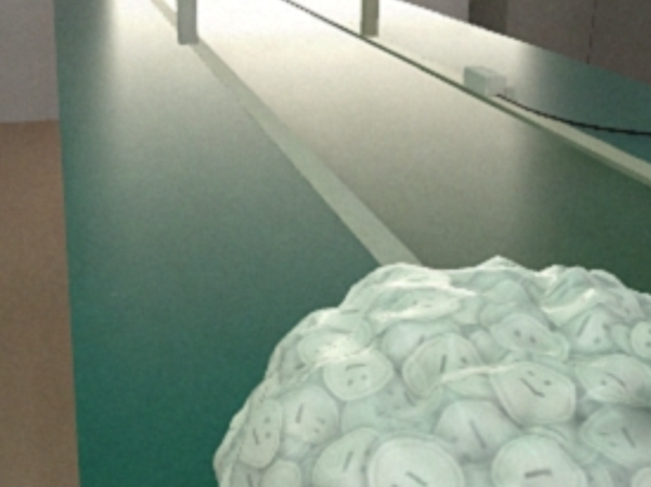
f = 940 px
The surface at [320, 86] to the surface at [396, 405], how far, in centimeters? Format: JSON
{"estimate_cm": 140.8}
Depth reading at the surface at [396, 405], in centimeters? Format: JSON
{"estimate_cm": 41.0}
Work out how far the surface at [455, 351] is from the camera's viewpoint. I need it in centimeters. Format: JSON
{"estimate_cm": 43.1}
Give the depth of the surface at [65, 152] relative to the camera. I need it in centimeters. Format: JSON
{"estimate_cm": 129.4}
Work out which of the surface at [320, 86] and the surface at [136, 308] is closer to the camera. Format: JSON
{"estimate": "surface at [136, 308]"}
How far back from the lens is the surface at [171, 206], in centimeters? Format: JSON
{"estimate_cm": 108.0}
